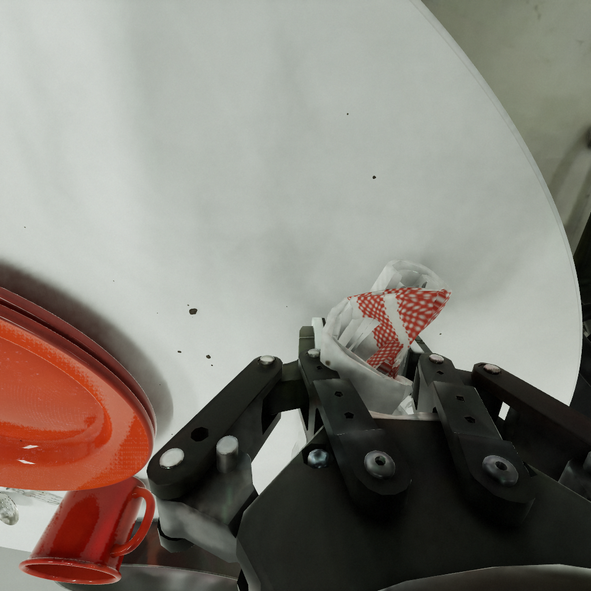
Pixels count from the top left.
more distant: the tea towel at <413, 301> or pixel <187, 154>: Pixel <187, 154>.
pixel <416, 59> distance from lens: 113 millimetres.
z offset the red mug at <86, 553> from pixel <103, 11>: 175 millimetres.
est. distance the tea towel at <413, 301> to the red mug at <86, 553>: 377 millimetres.
pixel <268, 363> camera range: 113 millimetres.
pixel <311, 16> depth value: 106 millimetres.
